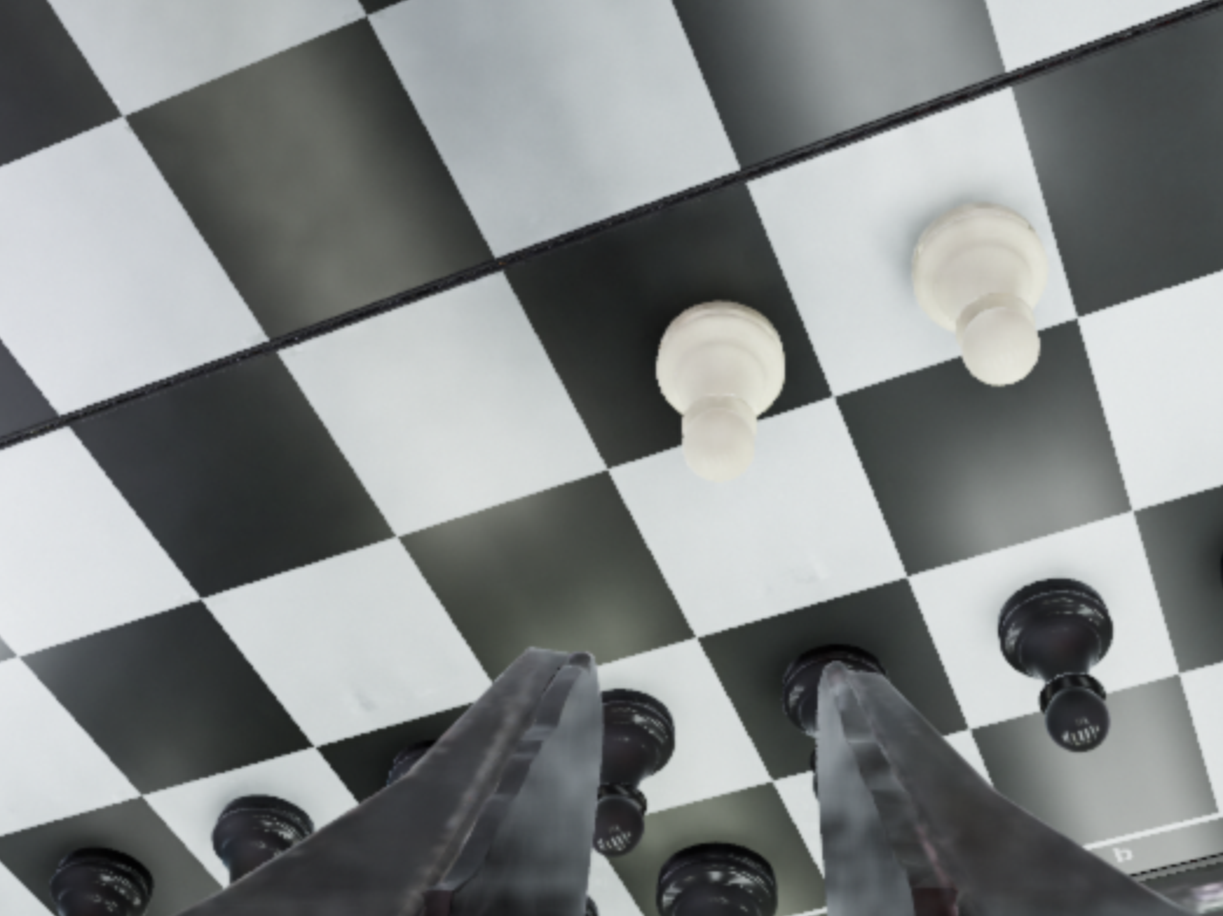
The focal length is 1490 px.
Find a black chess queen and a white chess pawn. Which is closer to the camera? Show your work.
Black chess queen: at (718, 886), depth ~ 23.7 cm
White chess pawn: at (739, 359), depth ~ 17.9 cm
Comparison: 17.9 < 23.7
Answer: white chess pawn
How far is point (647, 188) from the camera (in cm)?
17.4
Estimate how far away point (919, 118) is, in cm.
16.9
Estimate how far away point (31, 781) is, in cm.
23.5
